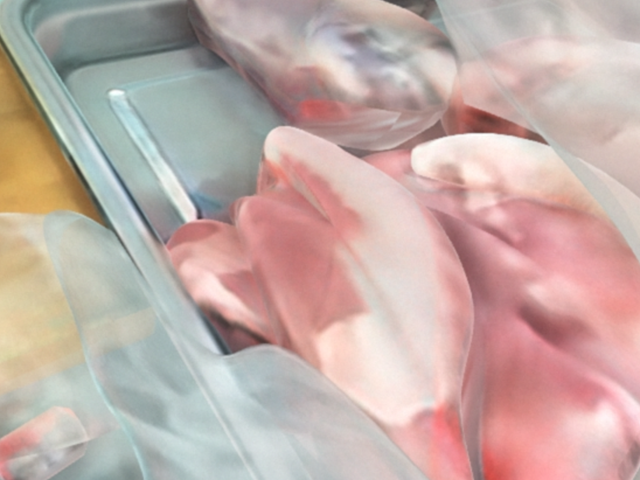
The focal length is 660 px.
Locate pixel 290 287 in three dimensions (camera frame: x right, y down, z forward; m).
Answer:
(-0.009, 0.015, 0.205)

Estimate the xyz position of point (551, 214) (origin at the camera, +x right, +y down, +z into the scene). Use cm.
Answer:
(9.0, -1.0, 26.7)

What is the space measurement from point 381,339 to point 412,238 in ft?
0.14

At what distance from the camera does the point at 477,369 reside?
0.23m

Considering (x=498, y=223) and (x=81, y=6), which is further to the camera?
(x=81, y=6)

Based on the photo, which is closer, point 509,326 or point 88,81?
point 509,326

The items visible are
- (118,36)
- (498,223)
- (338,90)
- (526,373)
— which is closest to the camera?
(526,373)

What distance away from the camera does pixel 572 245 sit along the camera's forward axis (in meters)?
0.26

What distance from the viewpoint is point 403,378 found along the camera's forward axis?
19.3cm

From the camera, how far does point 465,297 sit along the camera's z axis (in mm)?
220

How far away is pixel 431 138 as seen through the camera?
354 mm

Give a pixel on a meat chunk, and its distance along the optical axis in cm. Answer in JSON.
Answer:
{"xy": [342, 88], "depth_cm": 29.5}

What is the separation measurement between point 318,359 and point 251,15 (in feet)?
0.65

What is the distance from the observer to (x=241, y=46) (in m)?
0.32

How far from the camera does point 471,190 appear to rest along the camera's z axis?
274 millimetres

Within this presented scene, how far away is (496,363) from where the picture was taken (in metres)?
0.22

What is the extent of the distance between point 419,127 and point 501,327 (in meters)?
0.12

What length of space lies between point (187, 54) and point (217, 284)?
0.577ft
